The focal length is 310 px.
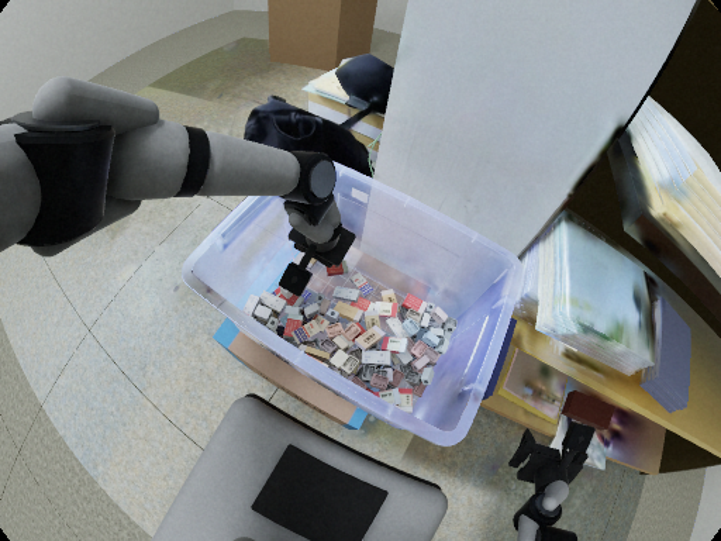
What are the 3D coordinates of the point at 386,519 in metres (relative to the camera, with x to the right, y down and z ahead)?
(0.046, 0.442, 0.415)

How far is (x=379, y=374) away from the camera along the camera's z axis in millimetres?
498

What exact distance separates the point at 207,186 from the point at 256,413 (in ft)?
1.398

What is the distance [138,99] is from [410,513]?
0.669 meters

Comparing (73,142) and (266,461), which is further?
(266,461)

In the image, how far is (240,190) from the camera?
26.9 centimetres

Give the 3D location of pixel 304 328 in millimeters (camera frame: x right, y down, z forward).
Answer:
(-97, 102, 519)

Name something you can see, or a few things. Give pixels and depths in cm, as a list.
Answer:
- beige eraser (362, 340): 51.4 cm

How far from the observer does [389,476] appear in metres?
0.468

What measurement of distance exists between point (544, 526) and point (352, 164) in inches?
27.72

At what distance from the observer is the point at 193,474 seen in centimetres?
41.7

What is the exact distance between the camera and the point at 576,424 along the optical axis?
13.00 inches

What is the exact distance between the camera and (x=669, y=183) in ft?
0.524

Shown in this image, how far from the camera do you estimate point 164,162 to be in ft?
0.605

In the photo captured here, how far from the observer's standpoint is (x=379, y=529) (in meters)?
0.404

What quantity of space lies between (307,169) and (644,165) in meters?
0.373

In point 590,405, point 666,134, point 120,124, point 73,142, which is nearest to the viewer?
point 73,142

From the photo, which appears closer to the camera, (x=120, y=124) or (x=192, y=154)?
(x=120, y=124)
